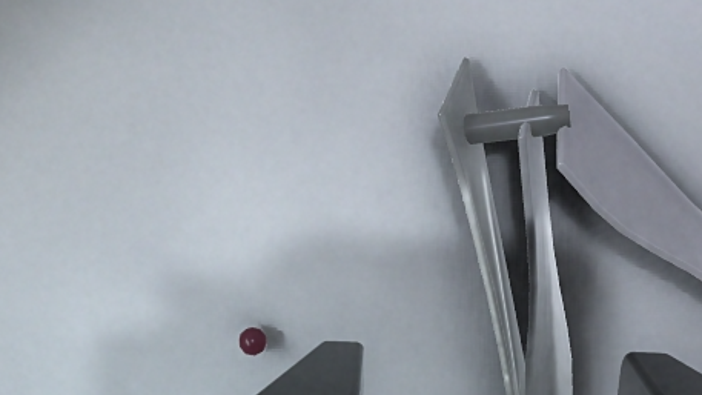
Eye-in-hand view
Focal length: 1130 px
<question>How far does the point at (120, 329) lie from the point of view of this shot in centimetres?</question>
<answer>about 16.1 cm</answer>
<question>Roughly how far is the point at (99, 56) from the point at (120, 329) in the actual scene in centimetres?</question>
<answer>about 4.0 cm</answer>
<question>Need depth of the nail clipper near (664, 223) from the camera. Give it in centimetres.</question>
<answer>about 14.1 cm</answer>
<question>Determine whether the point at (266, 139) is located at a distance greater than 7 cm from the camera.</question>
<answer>yes</answer>
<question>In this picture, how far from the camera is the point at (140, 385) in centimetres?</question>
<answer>about 16.4 cm</answer>
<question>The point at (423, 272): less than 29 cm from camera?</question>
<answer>yes</answer>
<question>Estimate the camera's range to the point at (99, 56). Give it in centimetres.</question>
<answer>about 14.8 cm</answer>
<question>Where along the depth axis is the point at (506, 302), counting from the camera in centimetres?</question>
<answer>about 14.8 cm</answer>
